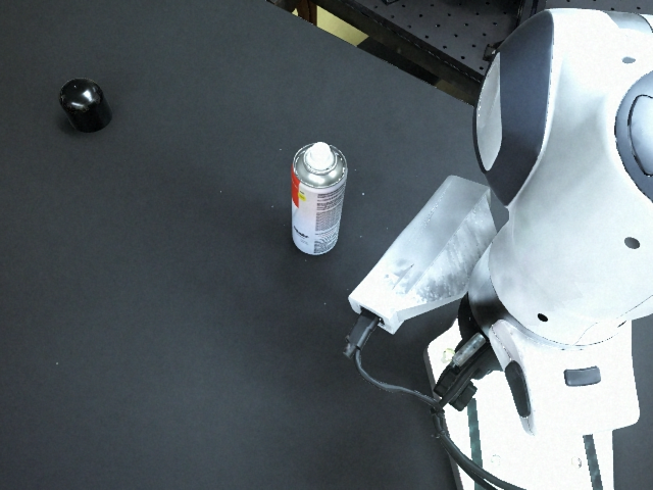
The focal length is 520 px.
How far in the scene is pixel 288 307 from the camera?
568mm

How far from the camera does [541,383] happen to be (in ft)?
0.978

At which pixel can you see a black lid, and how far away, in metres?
[82,99], 0.620 metres

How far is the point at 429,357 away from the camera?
0.530 m

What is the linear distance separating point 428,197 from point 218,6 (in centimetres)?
42.9

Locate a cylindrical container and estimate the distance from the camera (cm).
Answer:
[324, 173], 46.8 cm

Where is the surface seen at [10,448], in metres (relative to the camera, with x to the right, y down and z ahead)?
(-0.297, 0.192, 0.492)

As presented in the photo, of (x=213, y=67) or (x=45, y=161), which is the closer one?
(x=45, y=161)

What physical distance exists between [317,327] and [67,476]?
0.273 meters

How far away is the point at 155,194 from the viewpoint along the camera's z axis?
0.623m

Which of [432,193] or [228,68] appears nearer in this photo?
[432,193]

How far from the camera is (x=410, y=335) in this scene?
1.841 ft

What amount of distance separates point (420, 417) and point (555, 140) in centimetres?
35.7

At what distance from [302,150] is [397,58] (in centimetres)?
83.3

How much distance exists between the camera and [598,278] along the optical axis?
0.747 feet

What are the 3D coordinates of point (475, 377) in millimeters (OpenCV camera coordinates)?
(114, 101, 400)

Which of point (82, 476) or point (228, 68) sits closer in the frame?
point (82, 476)

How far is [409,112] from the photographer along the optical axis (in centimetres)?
70.0

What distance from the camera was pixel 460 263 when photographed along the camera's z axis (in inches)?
14.20
